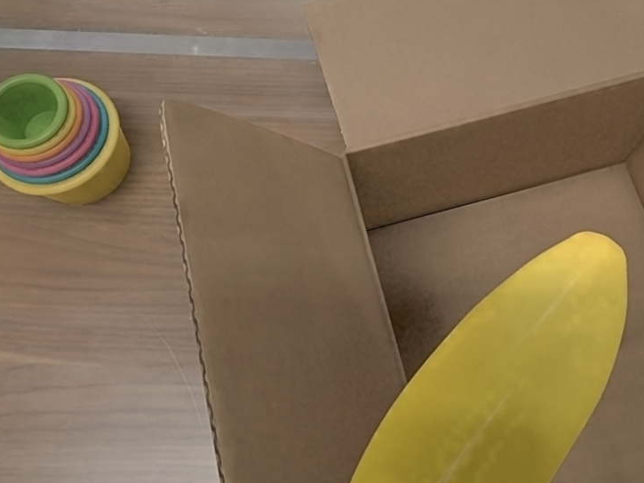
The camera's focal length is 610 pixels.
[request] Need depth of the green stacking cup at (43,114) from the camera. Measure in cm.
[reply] The depth is 43.4 centimeters.
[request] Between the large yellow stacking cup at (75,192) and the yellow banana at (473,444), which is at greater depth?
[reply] It's the large yellow stacking cup.
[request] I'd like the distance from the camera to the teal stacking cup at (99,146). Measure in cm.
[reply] The teal stacking cup at (99,146) sits about 42.0 centimeters away.
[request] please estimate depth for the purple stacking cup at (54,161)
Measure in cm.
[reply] Looks like 40.7 centimeters.
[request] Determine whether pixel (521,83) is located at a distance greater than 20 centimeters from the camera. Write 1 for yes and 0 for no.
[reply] 1
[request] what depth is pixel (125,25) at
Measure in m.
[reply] Around 0.509 meters.
